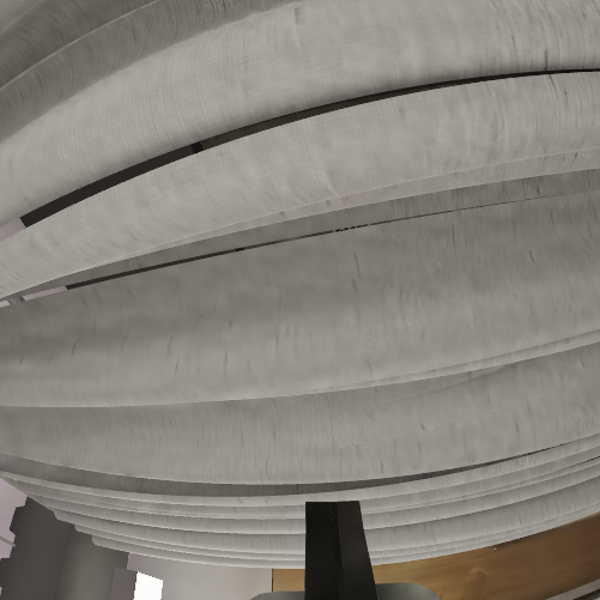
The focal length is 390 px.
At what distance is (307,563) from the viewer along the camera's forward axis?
0.06 m

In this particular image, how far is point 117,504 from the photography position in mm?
678

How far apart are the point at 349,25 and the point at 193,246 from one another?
1.039 feet

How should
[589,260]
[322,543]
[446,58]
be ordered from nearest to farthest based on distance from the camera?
[322,543] → [446,58] → [589,260]

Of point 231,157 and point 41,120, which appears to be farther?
point 41,120

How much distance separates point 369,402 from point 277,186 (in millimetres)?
379

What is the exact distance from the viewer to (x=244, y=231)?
1.342 ft

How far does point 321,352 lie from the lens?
1.205ft

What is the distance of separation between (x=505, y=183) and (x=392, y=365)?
221mm

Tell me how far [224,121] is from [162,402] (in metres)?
0.33

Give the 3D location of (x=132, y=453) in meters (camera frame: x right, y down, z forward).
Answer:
(-0.275, 0.253, 0.564)

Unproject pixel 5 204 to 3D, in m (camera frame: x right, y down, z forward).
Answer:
(-0.215, -0.066, 0.219)

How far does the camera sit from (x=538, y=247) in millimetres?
354

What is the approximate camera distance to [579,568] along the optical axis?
3.431 feet

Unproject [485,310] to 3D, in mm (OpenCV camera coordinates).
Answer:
(175, 12, 338)

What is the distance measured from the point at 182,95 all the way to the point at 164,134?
0.02 metres

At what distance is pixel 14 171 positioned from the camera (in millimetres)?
208

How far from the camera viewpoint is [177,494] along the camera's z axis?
578 millimetres

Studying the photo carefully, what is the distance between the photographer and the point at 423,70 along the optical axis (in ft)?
0.50

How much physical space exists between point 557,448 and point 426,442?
0.18 m

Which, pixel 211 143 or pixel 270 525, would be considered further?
pixel 211 143

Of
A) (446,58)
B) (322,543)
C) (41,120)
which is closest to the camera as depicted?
(322,543)
